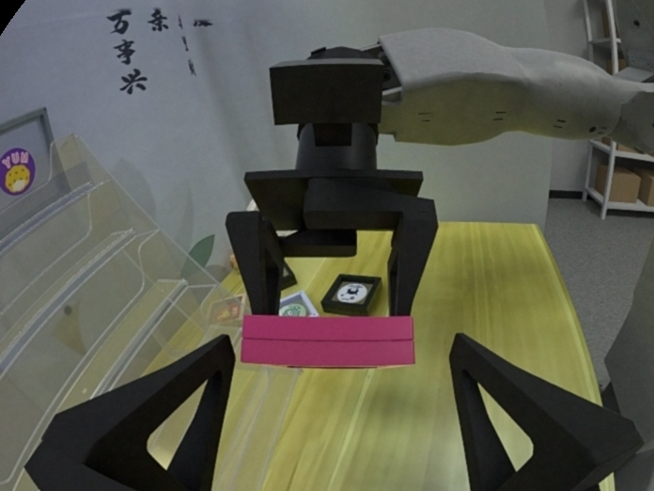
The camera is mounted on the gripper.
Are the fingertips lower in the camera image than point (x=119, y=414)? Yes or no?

No.

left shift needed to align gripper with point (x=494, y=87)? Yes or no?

No

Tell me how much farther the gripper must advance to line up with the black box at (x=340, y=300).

Approx. 25.3 centimeters.

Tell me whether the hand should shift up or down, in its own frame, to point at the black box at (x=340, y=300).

It's down.

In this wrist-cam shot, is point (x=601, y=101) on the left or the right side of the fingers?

Right, no doubt.

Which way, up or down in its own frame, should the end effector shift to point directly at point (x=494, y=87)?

Move up.

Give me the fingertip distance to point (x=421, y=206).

Point (x=421, y=206) is 8.6 centimeters away.

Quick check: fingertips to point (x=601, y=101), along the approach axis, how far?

About 17.0 centimeters, forward only.

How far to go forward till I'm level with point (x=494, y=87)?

I'd say 15.1 centimeters.

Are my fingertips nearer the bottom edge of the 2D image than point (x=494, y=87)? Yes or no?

Yes.

